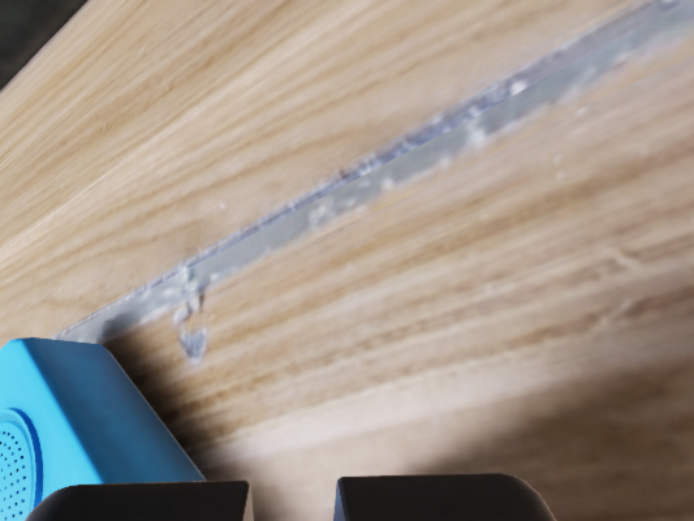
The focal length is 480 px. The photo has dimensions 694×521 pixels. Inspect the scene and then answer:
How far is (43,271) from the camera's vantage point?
0.30 metres

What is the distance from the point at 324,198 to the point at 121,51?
214 millimetres

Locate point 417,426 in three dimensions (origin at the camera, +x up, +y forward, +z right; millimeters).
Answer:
(-52, 152, 22)

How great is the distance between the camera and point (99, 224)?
0.903ft

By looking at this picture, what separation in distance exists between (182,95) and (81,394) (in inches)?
6.36

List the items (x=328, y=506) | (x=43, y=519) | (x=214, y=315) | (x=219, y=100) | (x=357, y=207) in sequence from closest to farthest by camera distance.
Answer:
(x=43, y=519), (x=328, y=506), (x=357, y=207), (x=214, y=315), (x=219, y=100)

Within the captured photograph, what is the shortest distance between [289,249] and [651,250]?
122 millimetres

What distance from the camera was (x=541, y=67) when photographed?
0.16m

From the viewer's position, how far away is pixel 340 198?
0.19 metres

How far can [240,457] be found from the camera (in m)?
0.18

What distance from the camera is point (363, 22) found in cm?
20.3

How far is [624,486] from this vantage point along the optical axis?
0.400 feet

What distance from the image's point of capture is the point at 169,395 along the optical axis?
0.21m

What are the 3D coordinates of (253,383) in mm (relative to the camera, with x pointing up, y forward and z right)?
(-49, 189, -37)

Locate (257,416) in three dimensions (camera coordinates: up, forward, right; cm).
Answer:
(-6.0, 18.4, -3.5)

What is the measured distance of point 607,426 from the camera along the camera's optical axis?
0.13 metres

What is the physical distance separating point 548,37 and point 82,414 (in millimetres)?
214

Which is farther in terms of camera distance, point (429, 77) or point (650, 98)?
point (429, 77)

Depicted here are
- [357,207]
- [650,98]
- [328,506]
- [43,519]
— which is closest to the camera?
[43,519]

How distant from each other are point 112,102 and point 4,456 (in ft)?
0.70

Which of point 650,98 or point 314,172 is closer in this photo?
point 650,98

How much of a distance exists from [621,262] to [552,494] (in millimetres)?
64

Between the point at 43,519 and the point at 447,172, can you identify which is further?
the point at 447,172
